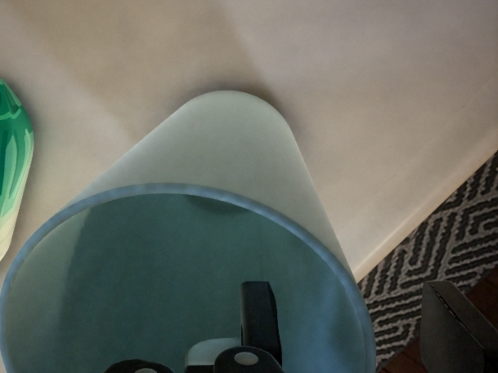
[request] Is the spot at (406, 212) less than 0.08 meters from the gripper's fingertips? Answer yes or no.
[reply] No.
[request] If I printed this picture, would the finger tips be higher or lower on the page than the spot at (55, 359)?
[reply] Higher.
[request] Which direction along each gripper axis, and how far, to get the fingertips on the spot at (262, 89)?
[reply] 0.015 meters to the left, 0.049 meters up, 0.102 meters forward.
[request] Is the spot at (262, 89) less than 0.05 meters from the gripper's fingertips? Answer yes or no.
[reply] No.
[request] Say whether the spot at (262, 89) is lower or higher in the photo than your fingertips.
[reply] Higher.
